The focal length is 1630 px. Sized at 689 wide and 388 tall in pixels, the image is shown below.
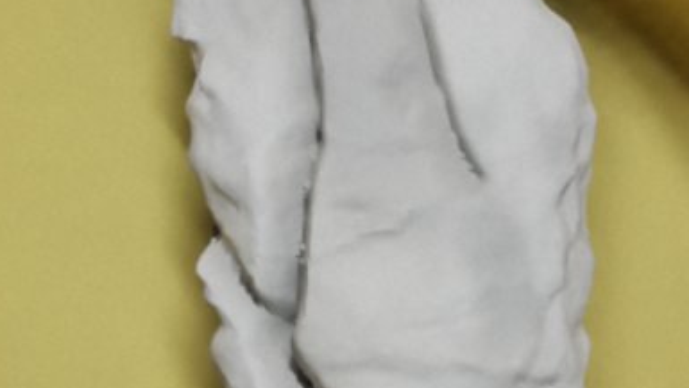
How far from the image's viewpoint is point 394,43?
141 mm

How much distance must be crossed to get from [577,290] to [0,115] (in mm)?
62

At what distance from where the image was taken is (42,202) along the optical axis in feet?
0.550

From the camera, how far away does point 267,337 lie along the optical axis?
143mm

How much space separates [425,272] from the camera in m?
0.137

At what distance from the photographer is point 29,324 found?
0.555 feet

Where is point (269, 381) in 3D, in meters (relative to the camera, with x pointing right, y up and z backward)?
(-0.006, -0.016, -0.141)

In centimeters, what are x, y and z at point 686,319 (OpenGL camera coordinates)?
(3.5, -1.3, -16.4)

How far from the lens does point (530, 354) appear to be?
0.459 ft

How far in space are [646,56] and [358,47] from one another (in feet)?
0.113

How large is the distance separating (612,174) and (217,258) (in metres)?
0.043

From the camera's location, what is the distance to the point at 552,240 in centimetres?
14.1

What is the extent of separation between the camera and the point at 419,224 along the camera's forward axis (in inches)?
5.41

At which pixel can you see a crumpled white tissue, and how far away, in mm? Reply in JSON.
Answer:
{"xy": [457, 356], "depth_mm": 137}
